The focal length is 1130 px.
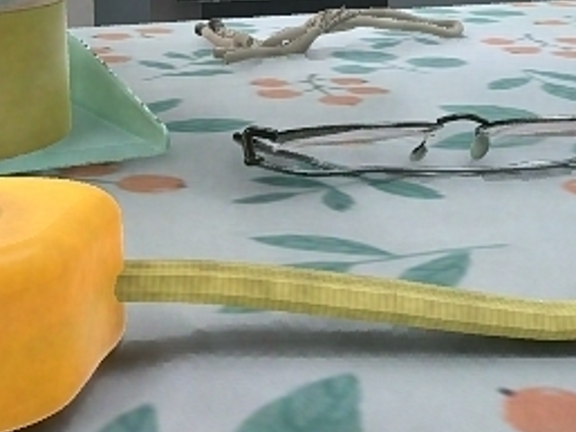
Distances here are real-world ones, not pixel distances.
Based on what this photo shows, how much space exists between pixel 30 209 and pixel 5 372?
34mm

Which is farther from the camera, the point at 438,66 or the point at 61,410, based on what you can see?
the point at 438,66

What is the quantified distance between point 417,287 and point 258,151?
14.5cm

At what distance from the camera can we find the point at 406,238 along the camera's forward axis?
0.985ft

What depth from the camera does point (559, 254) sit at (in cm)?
28.9

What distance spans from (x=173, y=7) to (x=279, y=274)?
2.162 feet

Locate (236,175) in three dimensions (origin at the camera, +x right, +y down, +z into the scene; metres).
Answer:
(-0.016, -0.013, 0.357)

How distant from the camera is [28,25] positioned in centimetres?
35.8

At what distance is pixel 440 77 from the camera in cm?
51.8

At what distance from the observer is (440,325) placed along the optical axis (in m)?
0.23

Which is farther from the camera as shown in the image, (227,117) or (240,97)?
(240,97)

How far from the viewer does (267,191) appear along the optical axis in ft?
1.12

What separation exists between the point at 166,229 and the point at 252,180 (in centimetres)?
5.6

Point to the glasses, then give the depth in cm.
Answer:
(375, 139), 37.4 cm

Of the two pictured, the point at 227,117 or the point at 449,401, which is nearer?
the point at 449,401

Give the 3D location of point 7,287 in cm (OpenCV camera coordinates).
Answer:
(-4.5, 1.2, 18.1)

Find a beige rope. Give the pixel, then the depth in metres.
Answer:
[227,43], 0.581 metres

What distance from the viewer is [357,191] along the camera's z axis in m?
0.34

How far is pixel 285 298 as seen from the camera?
0.22 meters
